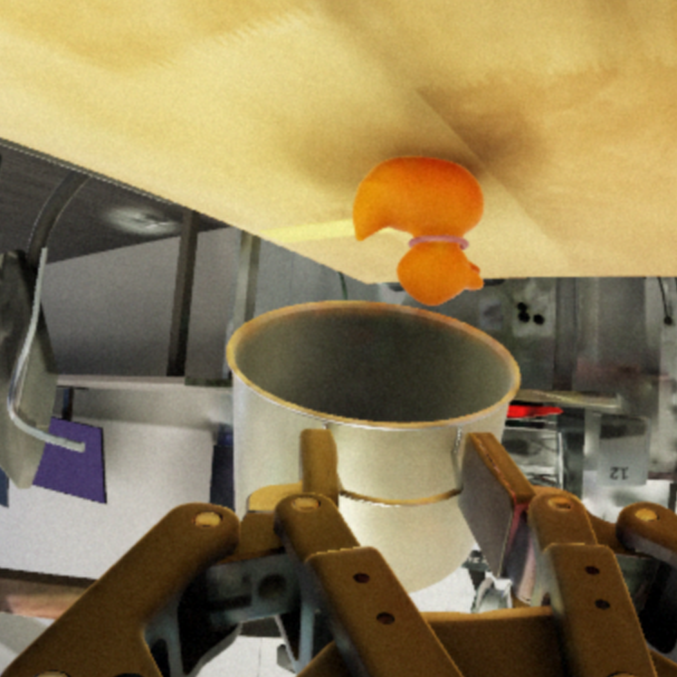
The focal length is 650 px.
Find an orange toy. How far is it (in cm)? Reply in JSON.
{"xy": [453, 207], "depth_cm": 22.0}
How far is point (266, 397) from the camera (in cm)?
18.0
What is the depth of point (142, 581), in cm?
9.7
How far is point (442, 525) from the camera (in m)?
0.192
